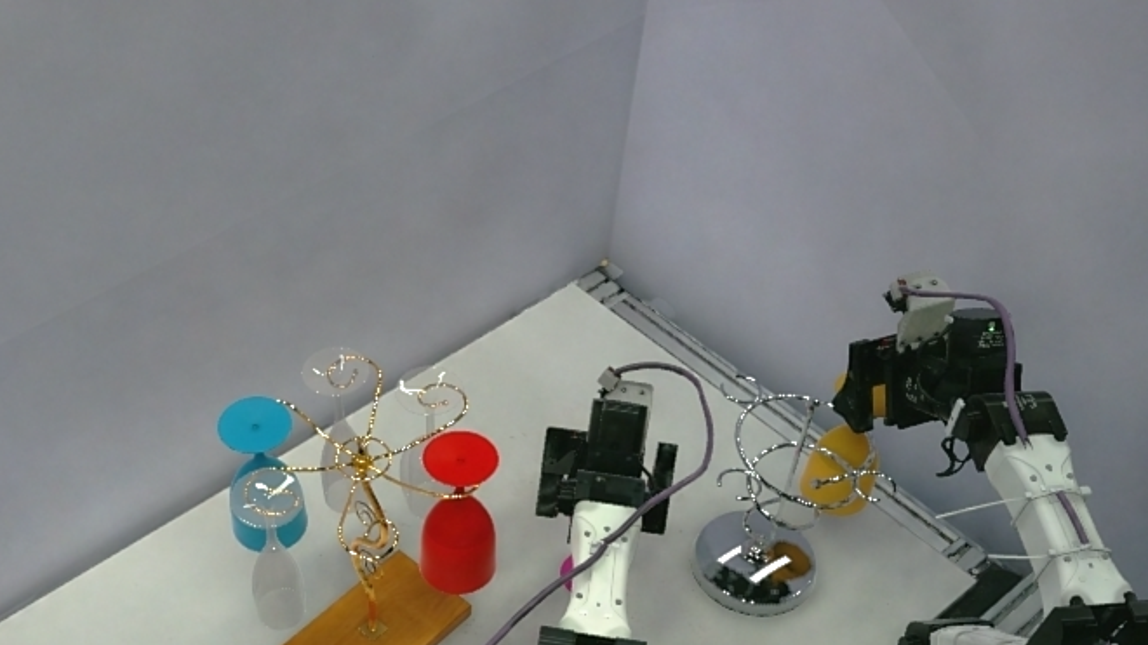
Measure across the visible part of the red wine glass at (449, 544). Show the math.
Physical span ≈ 7.6 cm
Endpoints: (421, 544), (495, 544)
Span in pixels = 495 − 421 = 74 px
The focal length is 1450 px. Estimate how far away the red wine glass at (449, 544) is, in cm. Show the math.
Distance from the camera = focal length × physical span ÷ span in pixels = 1450 × 7.6 ÷ 74 = 148.9 cm
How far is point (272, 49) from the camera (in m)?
1.454
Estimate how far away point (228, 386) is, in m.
1.746
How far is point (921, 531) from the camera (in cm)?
182.9
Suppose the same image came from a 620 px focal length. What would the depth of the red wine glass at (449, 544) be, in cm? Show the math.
Distance from the camera = focal length × physical span ÷ span in pixels = 620 × 7.6 ÷ 74 = 63.7 cm
